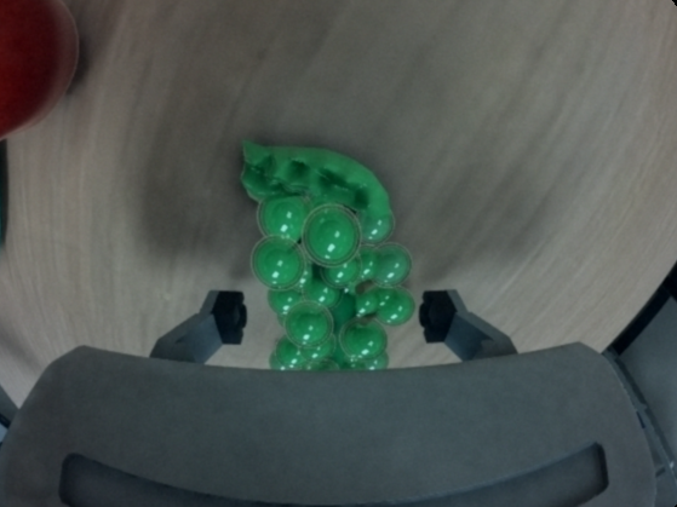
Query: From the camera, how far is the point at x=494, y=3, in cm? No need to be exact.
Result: 8 centimeters.
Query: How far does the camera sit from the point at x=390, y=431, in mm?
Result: 61 millimeters.
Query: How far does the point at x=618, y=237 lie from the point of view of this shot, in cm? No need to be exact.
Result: 14 centimeters.
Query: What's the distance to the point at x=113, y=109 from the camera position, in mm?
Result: 91 millimeters.
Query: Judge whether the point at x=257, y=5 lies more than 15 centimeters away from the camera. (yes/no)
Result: No.
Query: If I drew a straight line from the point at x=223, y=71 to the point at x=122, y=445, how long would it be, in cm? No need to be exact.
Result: 12 centimeters.
